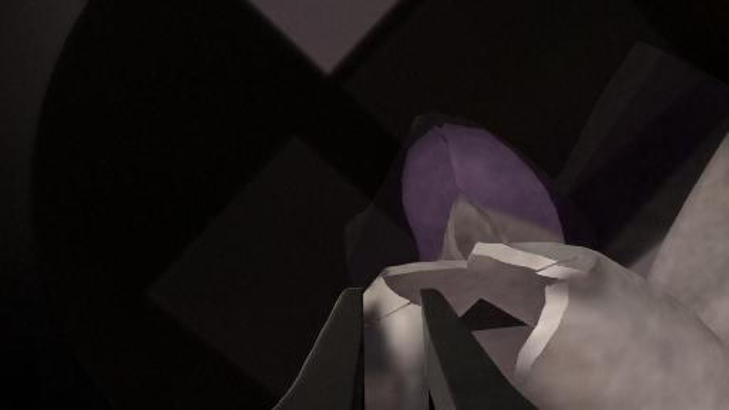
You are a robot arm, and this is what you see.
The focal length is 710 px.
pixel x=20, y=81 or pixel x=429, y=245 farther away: pixel x=429, y=245
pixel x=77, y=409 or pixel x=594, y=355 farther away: pixel x=77, y=409
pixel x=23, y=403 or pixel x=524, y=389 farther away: pixel x=23, y=403
